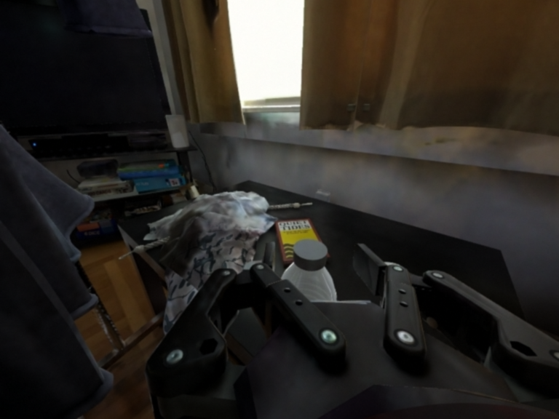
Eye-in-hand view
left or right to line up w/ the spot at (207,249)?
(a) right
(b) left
b
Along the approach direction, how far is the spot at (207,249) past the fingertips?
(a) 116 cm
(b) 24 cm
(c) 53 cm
b
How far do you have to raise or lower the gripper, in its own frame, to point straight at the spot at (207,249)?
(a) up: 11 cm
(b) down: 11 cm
b
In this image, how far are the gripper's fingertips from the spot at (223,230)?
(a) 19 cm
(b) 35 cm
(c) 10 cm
b
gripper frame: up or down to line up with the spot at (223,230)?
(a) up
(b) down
b
